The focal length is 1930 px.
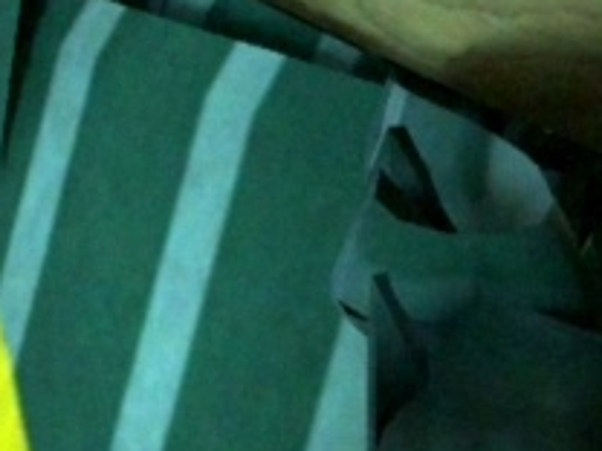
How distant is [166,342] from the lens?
0.186m

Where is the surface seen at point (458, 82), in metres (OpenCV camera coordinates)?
(0.015, -0.014, 0.188)

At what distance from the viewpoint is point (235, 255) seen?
181mm

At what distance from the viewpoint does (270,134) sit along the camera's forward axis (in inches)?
7.05

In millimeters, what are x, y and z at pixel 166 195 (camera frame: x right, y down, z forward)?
(-13, -3, 189)

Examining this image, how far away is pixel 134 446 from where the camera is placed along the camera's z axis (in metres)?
0.188

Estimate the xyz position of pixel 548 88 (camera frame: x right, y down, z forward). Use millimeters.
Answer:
(23, -13, 178)

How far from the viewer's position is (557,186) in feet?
0.521

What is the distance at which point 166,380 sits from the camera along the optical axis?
18.6 centimetres

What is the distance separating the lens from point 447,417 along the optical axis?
9.2 centimetres

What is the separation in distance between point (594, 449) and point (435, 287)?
11 mm

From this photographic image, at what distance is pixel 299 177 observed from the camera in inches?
6.91

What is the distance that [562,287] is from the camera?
95 mm
